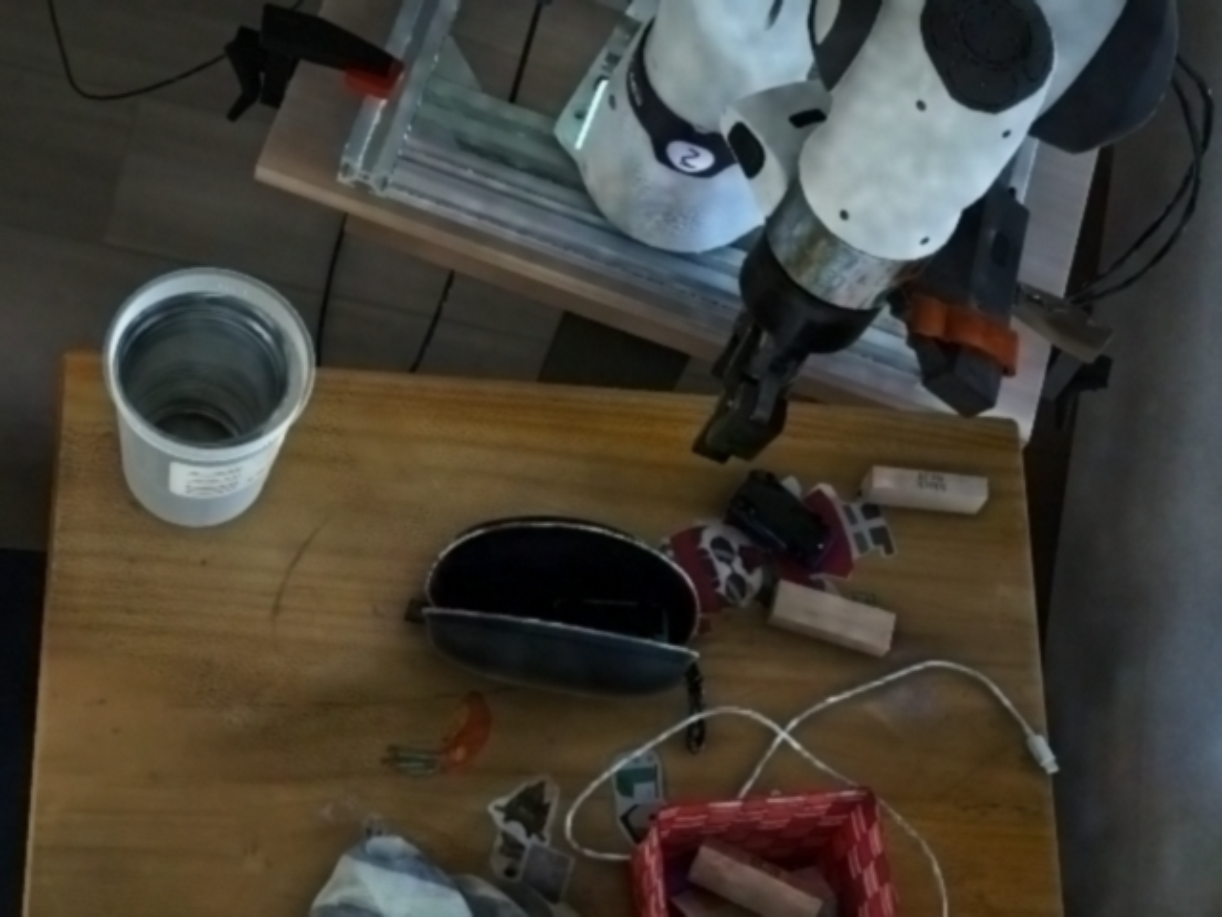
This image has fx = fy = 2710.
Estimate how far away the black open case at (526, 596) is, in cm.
163.0
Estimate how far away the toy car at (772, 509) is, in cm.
167.5
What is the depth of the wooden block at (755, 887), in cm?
151.8
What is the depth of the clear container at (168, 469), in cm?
148.9
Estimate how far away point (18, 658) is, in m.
2.101
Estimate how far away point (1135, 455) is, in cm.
249.7
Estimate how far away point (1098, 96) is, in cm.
135.9
